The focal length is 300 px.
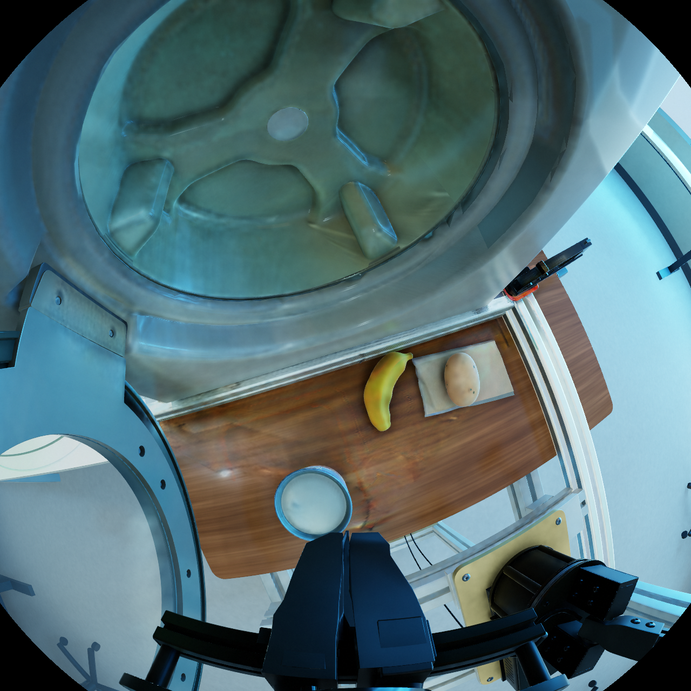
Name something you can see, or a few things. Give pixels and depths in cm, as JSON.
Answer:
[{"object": "light brown potato", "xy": [465, 369], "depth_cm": 29.5}, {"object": "blue soup can", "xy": [313, 515], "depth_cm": 21.2}, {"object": "yellow banana", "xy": [384, 376], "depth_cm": 30.0}]

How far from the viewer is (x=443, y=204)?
200mm

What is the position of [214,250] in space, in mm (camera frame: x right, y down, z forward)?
(-109, -79, 221)

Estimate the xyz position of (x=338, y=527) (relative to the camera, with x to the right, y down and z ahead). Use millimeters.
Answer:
(-6, 147, 209)

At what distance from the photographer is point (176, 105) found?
0.12 m

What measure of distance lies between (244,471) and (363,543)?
0.26 metres

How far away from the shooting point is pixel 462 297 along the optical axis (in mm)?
259

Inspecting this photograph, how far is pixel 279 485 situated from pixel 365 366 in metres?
0.17

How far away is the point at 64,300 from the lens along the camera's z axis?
9.2 centimetres

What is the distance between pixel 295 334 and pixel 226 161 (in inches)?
5.87

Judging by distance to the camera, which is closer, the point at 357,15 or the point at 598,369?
the point at 357,15

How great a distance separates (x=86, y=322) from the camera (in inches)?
4.28

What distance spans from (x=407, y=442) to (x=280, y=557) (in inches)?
7.55

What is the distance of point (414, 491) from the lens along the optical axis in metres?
0.29

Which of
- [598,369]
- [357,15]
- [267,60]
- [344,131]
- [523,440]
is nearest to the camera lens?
[357,15]

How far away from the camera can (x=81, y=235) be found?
92 millimetres

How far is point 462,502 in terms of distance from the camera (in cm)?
28.5

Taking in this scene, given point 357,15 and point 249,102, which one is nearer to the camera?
point 357,15
